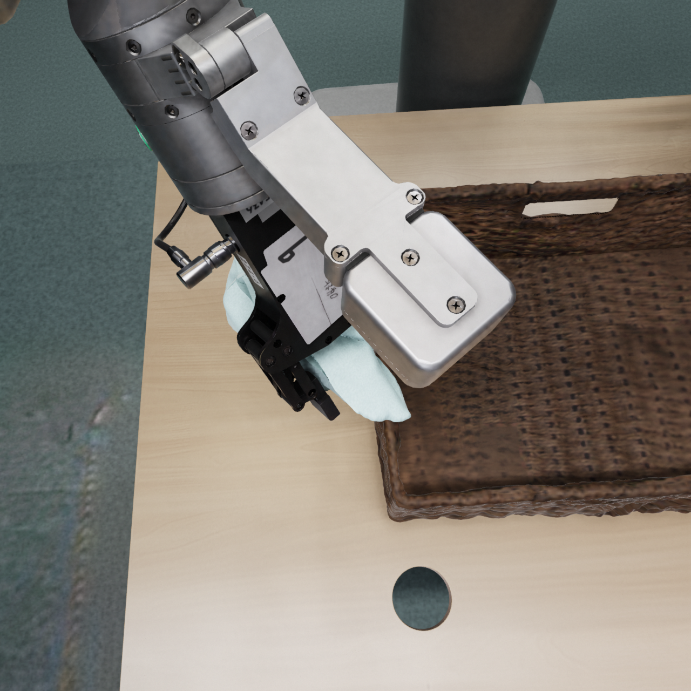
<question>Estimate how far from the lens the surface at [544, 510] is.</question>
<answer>48.0 centimetres</answer>
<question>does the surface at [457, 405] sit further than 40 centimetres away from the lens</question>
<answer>yep</answer>
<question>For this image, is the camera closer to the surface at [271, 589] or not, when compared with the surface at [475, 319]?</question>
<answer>nope</answer>
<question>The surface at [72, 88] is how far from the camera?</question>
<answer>149.8 centimetres</answer>
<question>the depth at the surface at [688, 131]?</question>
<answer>66.1 centimetres</answer>
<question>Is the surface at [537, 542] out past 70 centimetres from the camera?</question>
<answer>nope</answer>
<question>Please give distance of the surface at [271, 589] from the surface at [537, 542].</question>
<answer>23.1 centimetres</answer>
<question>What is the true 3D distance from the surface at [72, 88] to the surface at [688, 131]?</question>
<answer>142.7 centimetres</answer>
